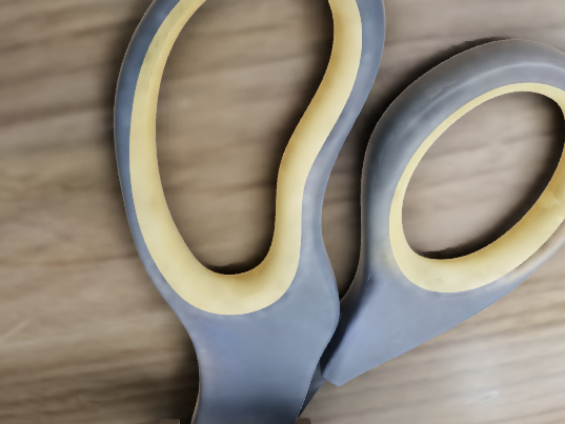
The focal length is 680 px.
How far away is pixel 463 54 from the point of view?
108mm

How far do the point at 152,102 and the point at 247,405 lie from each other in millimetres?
68

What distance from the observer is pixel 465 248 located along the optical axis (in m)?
0.135

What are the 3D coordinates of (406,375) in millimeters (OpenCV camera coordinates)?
(29, 37, 152)

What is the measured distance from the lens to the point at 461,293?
125 millimetres

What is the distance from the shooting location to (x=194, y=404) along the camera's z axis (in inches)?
6.04

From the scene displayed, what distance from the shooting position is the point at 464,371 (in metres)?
0.152

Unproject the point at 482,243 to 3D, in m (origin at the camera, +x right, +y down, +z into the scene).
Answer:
(0.041, 0.006, 0.134)

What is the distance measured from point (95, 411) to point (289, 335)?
0.193 feet

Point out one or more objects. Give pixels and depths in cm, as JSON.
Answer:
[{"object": "grey scissors", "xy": [262, 344], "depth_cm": 12.9}]

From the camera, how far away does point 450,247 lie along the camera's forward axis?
0.134 metres

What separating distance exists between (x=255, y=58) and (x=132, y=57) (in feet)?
0.072

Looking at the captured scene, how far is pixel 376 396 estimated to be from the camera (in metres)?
0.155

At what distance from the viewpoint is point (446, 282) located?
125 millimetres
